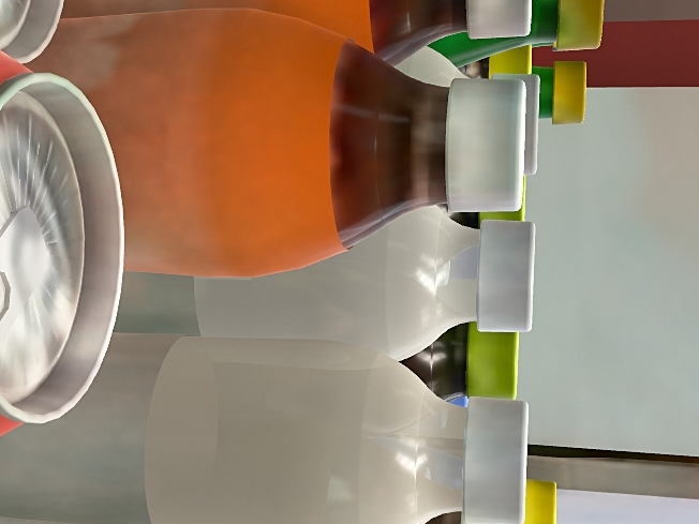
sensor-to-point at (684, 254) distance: 1.130 metres
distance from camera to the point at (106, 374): 0.255 metres
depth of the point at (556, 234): 1.168 metres
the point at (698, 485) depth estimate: 0.980 metres
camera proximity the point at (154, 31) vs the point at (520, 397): The point at (154, 31)
